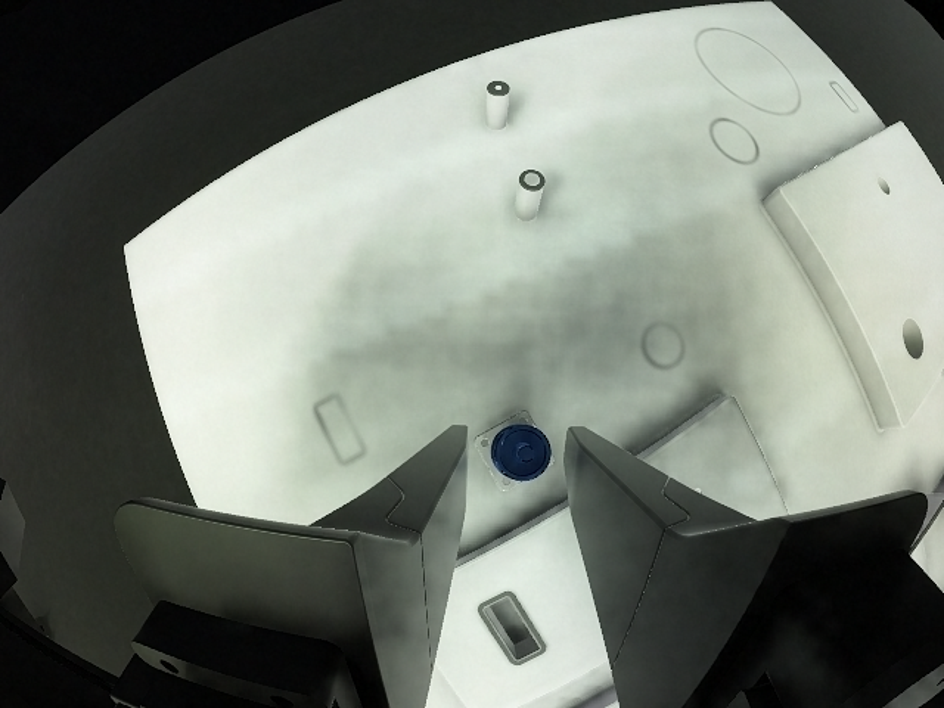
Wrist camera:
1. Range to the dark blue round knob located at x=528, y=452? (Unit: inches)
It's 3.7 inches away.
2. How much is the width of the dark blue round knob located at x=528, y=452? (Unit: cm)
About 1.4 centimetres.
